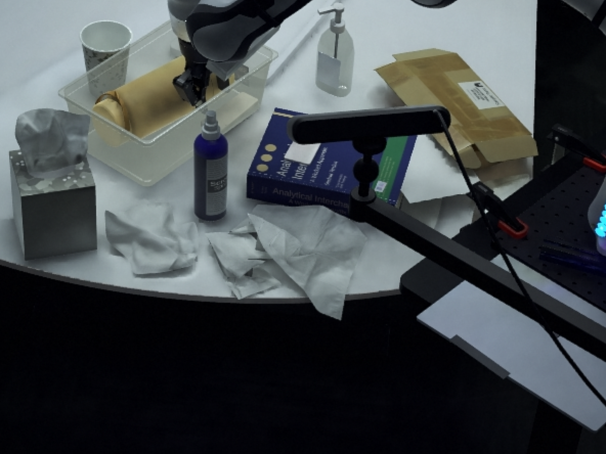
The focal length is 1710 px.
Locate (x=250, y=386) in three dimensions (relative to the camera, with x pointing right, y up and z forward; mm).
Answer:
(-104, -313, 3367)

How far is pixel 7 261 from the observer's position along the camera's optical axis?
100.52 inches

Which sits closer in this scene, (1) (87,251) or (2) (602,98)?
(1) (87,251)

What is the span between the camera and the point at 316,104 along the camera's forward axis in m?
2.88

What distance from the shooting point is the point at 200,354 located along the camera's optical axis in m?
3.42

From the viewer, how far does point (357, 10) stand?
10.130 feet

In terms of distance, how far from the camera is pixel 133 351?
11.209 feet

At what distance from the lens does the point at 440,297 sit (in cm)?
234.0

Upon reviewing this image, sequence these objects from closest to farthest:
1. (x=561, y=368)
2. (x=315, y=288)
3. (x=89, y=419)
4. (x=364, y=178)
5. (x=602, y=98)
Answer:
(x=364, y=178)
(x=561, y=368)
(x=315, y=288)
(x=89, y=419)
(x=602, y=98)

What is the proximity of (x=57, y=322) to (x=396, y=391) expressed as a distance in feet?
2.28

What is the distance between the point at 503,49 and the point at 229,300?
79.9 centimetres

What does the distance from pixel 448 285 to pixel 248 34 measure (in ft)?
1.51

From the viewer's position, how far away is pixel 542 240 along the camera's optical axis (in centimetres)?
242.4

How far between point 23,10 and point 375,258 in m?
0.85

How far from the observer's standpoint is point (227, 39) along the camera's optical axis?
2450 millimetres

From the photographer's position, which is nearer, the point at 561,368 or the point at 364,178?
the point at 364,178

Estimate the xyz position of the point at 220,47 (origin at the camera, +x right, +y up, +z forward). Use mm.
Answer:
(-119, 259, 2462)
